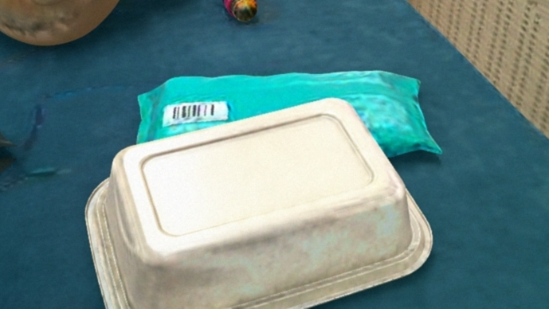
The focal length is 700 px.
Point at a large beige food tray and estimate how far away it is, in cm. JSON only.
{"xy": [264, 229], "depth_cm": 35.6}
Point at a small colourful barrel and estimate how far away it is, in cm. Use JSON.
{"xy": [245, 8], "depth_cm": 65.4}
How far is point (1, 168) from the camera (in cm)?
49.1
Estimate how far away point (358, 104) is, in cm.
48.2
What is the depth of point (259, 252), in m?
0.360
